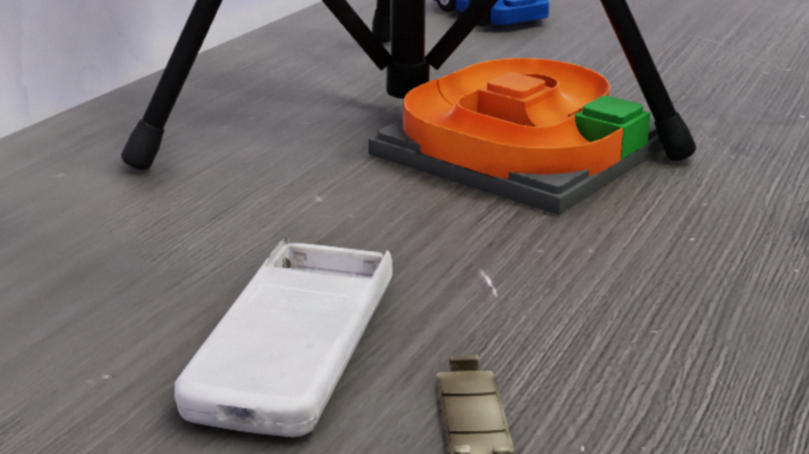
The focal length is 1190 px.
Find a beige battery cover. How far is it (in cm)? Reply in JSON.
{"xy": [464, 389], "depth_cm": 46.3}
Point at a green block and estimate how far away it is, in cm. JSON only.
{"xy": [611, 120], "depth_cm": 65.6}
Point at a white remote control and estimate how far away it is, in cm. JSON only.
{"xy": [293, 308], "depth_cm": 48.8}
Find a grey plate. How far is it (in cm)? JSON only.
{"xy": [515, 188], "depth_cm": 62.6}
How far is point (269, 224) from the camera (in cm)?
60.0
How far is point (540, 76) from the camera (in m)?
0.732
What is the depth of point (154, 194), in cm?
63.1
